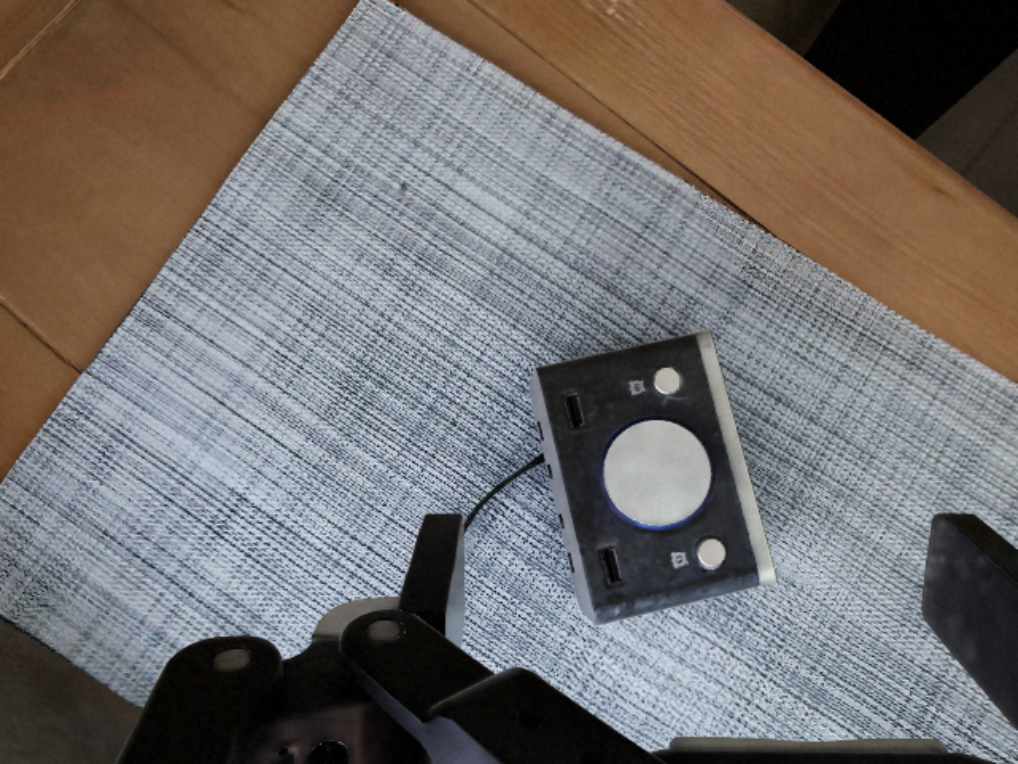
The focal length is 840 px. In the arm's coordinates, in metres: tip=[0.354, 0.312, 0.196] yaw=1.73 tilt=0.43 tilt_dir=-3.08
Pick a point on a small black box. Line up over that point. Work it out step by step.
Small black box: at (652, 471)
Where the gripper would land: (597, 524)
Gap right in the picture ≈ 0.020 m
Gap up in the picture ≈ 0.019 m
Picture right, in the arm's axes = (cos(yaw), sin(yaw)) = (cos(1.73), sin(1.73)) = (-0.159, 0.987)
Picture up, in the arm's axes = (-sin(yaw), cos(yaw)) = (-0.987, -0.159)
Move = gap right · picture right + gap up · picture up = 0.020 · (-0.159, 0.987) + 0.019 · (-0.987, -0.159) = (-0.022, 0.017) m
Target = tip + move = (0.354, 0.312) + (-0.022, 0.017) = (0.332, 0.329) m
Distance to move = √((-0.022)² + 0.017²) = 0.028 m
Lined up already (within 0.02 m)? 0.028 ≥ 0.02, so no
